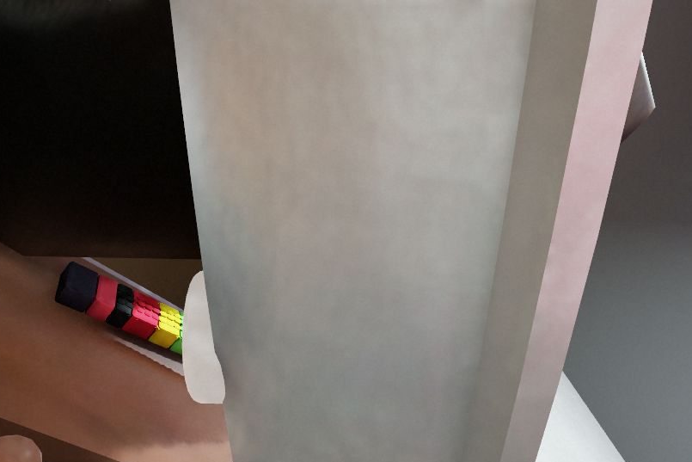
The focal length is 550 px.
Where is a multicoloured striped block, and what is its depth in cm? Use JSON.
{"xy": [76, 296], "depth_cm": 23.9}
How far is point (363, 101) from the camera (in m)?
0.04
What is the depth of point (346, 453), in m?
0.06
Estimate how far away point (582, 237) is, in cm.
3.7
